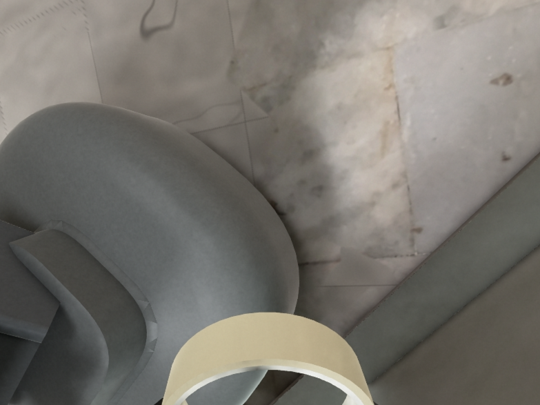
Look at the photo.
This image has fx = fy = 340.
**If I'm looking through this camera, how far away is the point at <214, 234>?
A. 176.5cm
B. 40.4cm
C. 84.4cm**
B

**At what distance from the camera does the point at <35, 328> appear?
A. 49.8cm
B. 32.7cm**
B

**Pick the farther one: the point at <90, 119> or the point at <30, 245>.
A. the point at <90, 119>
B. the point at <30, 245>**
A

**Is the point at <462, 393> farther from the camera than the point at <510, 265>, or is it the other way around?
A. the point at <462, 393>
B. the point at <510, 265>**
B

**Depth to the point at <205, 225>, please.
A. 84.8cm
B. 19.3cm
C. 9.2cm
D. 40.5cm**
D

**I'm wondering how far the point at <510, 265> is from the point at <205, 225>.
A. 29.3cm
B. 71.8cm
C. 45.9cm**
C

